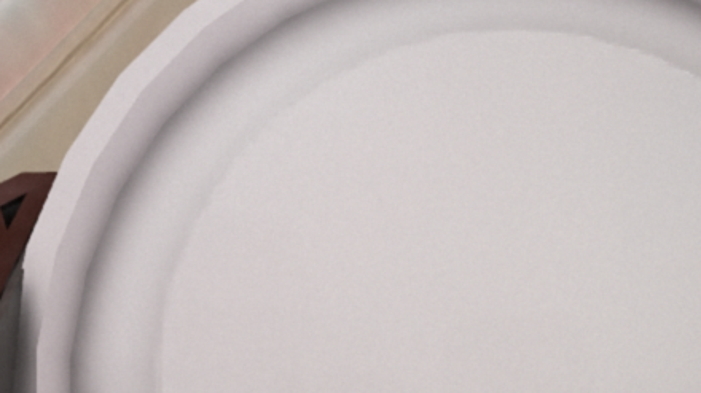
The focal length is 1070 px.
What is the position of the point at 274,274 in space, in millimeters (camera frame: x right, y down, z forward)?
(-5, 5, 66)

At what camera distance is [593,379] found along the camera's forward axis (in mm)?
64

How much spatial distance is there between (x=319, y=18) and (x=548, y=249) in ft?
0.071

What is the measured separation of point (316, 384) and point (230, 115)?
0.019 meters

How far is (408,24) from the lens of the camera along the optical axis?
72 mm

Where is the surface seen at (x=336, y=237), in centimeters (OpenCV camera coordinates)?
(-0.1, 0.3, 6.7)

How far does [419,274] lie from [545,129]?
0.013 meters

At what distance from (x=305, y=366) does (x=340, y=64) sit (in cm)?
2.0

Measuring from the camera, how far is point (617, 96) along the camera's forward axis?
70mm

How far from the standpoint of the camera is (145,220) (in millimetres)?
68

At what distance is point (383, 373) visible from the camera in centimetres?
6.4

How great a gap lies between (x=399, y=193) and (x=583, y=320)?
0.045 ft

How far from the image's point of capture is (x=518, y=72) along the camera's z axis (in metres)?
0.070

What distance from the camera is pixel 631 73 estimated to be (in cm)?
7.1

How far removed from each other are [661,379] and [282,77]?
0.030m

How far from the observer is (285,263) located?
66 mm

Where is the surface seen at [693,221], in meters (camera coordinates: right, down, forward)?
(0.021, 0.002, 0.068)

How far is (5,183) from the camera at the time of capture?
7.2cm
